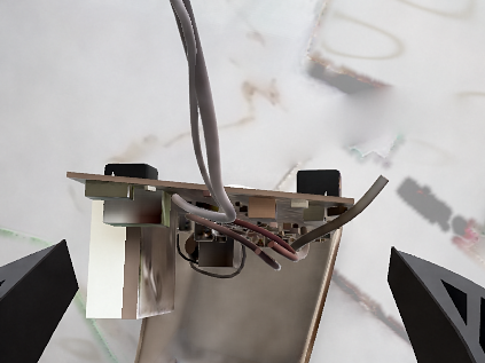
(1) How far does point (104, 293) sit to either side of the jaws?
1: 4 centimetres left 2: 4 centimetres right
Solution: 1
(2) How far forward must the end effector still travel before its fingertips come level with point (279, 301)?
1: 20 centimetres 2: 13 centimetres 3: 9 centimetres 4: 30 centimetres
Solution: 2
